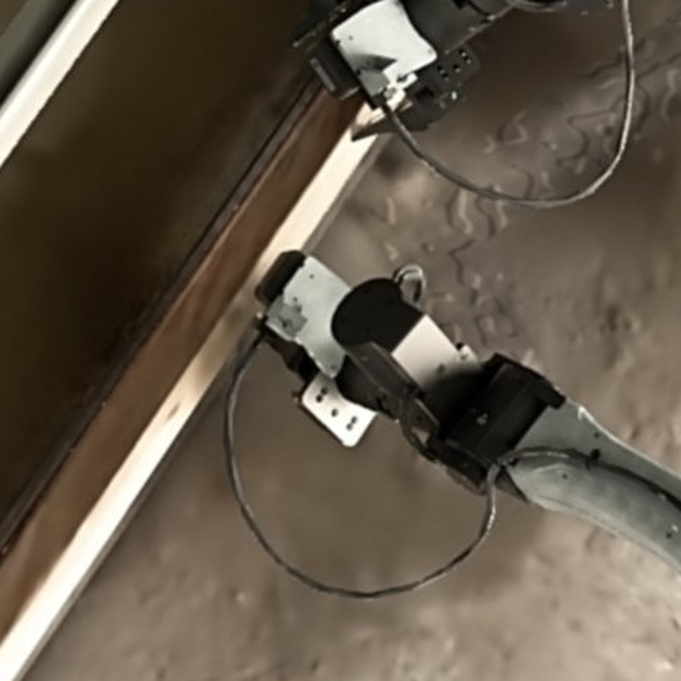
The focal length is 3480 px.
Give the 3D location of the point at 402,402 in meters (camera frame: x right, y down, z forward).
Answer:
(0.041, 0.041, 2.326)

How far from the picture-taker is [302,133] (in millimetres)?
2461

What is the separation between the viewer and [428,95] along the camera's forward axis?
2426 mm

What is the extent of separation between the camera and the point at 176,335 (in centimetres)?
242.6

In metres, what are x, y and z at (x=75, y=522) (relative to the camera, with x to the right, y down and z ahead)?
(-0.183, 0.125, 2.393)

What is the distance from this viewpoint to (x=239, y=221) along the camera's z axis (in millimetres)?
2446

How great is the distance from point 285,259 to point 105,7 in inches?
28.58

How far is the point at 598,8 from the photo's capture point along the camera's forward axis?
232.7 cm

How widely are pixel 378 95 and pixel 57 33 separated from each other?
29.52 inches

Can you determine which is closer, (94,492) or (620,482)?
(620,482)

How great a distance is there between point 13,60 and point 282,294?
2.555 feet

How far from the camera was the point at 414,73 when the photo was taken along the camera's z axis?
2.40 m

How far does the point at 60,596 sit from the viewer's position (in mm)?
2444

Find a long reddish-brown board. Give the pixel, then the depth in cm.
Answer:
(177, 332), 242.6 cm

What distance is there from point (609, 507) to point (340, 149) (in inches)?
14.96

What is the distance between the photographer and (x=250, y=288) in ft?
8.05
